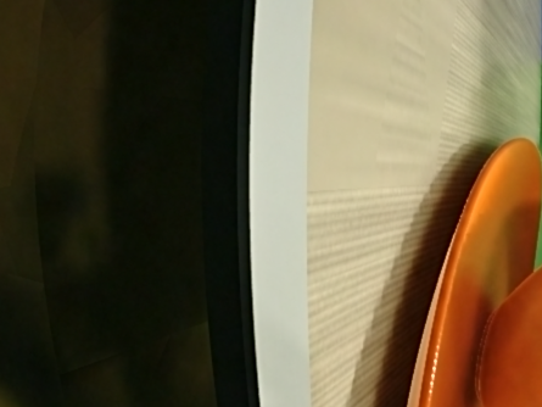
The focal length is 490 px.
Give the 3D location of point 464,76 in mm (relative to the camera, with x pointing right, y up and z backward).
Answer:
(75, 54, -185)

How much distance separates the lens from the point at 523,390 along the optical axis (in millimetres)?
175

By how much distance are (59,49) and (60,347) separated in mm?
234

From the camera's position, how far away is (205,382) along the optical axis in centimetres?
51.1

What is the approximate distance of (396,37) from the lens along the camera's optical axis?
0.131 m

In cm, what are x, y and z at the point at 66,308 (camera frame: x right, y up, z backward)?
(-17.2, -7.8, -38.1)

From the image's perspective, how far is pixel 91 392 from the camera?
39.6 cm

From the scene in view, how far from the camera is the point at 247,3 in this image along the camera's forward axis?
0.275ft

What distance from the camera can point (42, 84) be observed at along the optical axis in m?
0.358

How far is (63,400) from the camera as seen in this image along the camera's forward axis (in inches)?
14.70

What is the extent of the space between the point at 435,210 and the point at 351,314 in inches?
2.52

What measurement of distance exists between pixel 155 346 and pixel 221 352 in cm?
39.5

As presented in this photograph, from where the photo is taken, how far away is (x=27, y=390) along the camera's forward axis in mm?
428

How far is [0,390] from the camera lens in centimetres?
48.1

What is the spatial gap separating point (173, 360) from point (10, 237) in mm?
200

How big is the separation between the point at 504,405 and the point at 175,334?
35.6cm

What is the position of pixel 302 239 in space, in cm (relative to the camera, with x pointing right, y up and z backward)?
(0.6, -0.7, -10.1)
